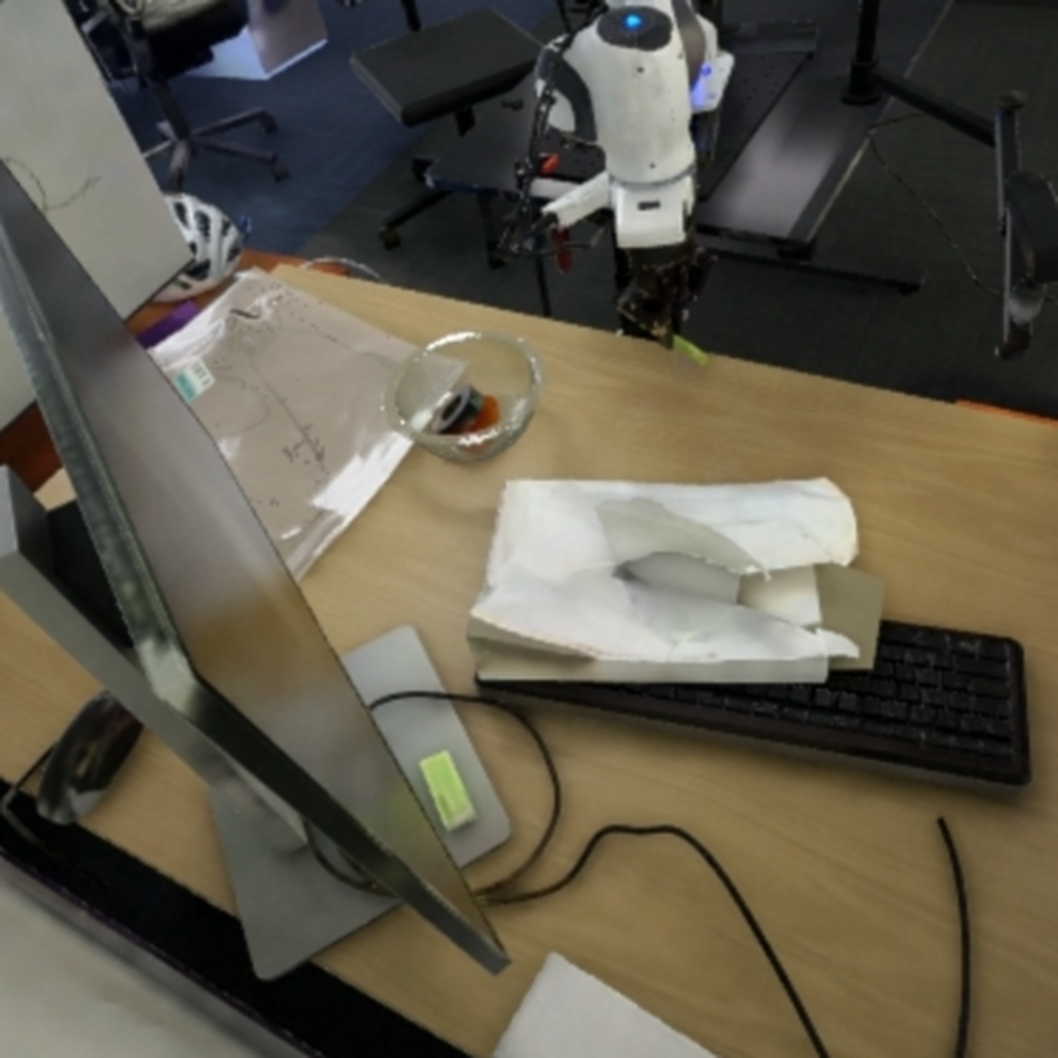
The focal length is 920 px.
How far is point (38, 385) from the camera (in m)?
0.334
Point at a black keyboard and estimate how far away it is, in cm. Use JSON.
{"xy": [948, 675], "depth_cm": 74.6}
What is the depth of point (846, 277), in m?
2.206
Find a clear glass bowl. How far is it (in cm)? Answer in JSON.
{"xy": [524, 376], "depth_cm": 102.3}
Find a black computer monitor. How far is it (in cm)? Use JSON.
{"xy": [228, 669], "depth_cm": 29.1}
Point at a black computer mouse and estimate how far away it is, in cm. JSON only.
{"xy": [75, 772], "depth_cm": 79.0}
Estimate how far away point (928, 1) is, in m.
1.547
